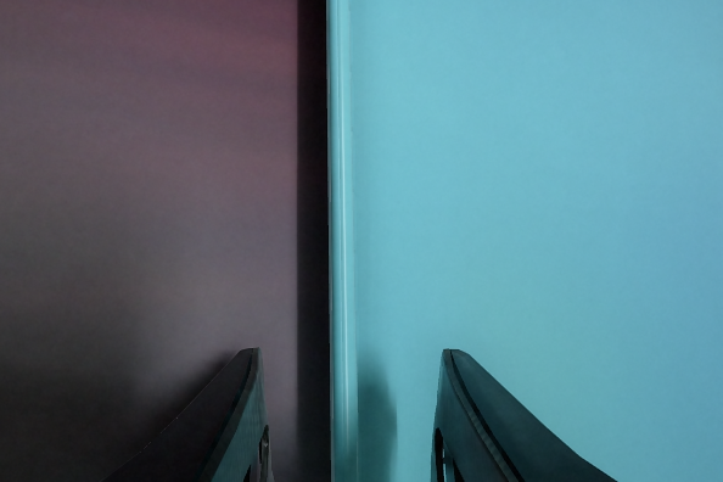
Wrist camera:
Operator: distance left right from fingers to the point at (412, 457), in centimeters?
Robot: 1.3 right
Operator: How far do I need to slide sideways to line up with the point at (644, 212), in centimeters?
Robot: 8.6 right
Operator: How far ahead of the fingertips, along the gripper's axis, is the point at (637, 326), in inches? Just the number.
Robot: 2.2
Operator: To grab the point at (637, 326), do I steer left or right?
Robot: right
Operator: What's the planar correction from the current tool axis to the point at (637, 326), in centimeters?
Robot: 7.8 right, 3.1 down
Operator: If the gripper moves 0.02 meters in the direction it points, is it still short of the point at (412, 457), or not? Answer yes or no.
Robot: No
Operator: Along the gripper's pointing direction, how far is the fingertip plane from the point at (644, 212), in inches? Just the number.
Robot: 3.1
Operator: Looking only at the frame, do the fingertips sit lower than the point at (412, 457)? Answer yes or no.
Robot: No
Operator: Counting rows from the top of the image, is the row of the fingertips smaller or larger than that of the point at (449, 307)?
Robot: Larger
